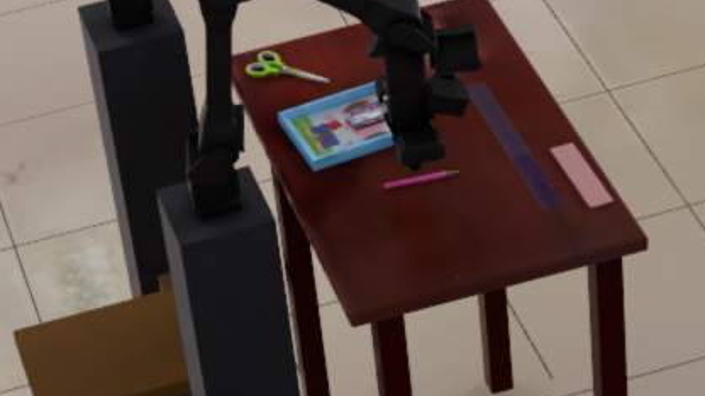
(1) Can you tell how far pixel [597, 278] is from the camera (m)?
Solution: roughly 3.67 m
(2) What's the straight distance from the green handled scissors seen at [277, 66] over to the clear purple ruler seen at [482, 92] (m)?
Solution: roughly 0.32 m
(3) depth from camera for pixel [268, 315]
Give it in m.
Solution: roughly 3.79 m
